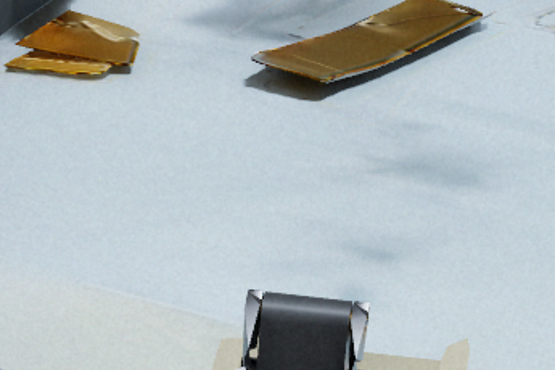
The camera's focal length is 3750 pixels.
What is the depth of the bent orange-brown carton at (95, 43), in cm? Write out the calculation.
Real size ≈ 4.5 cm
Endpoints: (24, 37), (138, 48)
Size in pixels = √((138 − 24)² + (48 − 37)²) = 115 px
Distance from the camera = focal length × real size ÷ size in pixels = 3750 × 4.5 ÷ 115 = 146.7 cm
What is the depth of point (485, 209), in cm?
134.3
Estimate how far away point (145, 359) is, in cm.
120.7
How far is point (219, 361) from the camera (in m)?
1.203
